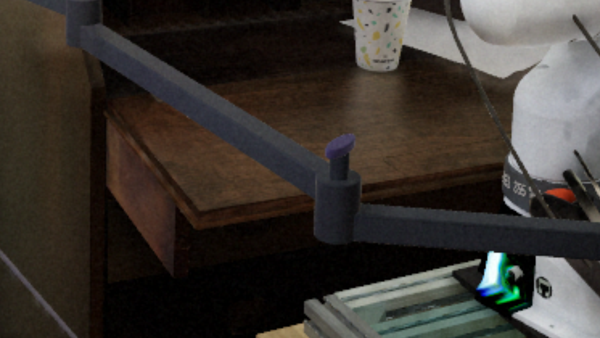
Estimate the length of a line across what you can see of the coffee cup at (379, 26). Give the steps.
Actual size ≈ 7.2 cm
Edge pixels: (354, 26), (405, 26)
Apparent size = 405 - 354 = 51 px
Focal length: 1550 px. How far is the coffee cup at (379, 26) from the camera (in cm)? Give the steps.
Depth = focal length · actual size / apparent size = 1550 · 7.2 / 51 = 218.8 cm
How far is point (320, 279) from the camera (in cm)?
228.8
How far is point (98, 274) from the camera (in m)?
2.124
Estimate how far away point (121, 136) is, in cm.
198.9
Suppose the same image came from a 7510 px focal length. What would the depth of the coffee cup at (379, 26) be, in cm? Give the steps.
Depth = focal length · actual size / apparent size = 7510 · 7.2 / 51 = 1060.2 cm
